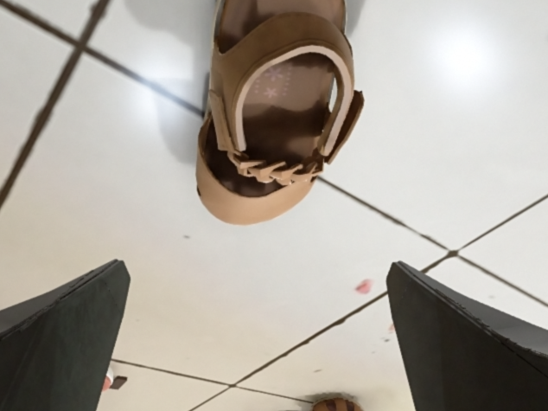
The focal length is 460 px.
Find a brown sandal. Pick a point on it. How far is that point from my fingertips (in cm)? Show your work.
Where the fingertips would meet: at (255, 256), depth ≈ 14.8 cm
Brown sandal: at (261, 105), depth ≈ 22.9 cm
Ahead = object depth − fingertip depth = 22.9 − 14.8 = 8.1 cm
Right of the fingertips ≈ 0.2 cm
Down from the fingertips ≈ -6.8 cm
Straight-line distance = √(ahead² + right² + down²) = √(8.1² + 0.2² + (-6.8)²) = 10.6 cm
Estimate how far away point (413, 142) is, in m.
0.276
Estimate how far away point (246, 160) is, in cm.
18.5
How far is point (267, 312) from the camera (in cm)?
41.5
